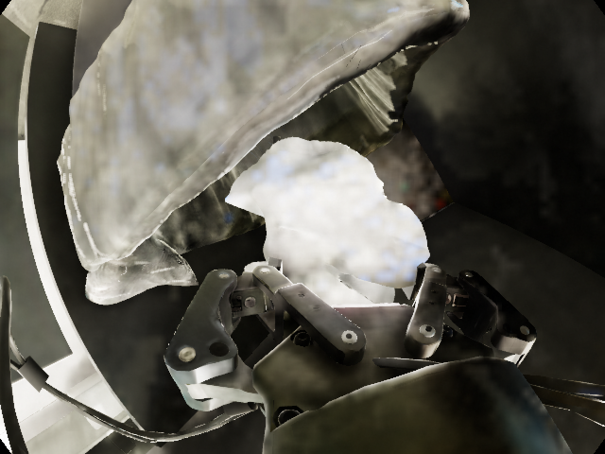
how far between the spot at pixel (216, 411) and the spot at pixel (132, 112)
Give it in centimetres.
It comes to 31.2 centimetres.
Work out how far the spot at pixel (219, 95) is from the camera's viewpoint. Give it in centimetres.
I'd estimate 8.2 centimetres.
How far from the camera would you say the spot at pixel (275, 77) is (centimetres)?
Depth: 7.4 centimetres.
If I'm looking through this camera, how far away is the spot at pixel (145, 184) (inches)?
It's 4.1 inches away.
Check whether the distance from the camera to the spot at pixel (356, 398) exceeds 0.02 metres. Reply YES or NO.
YES
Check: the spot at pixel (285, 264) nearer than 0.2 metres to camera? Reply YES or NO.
YES
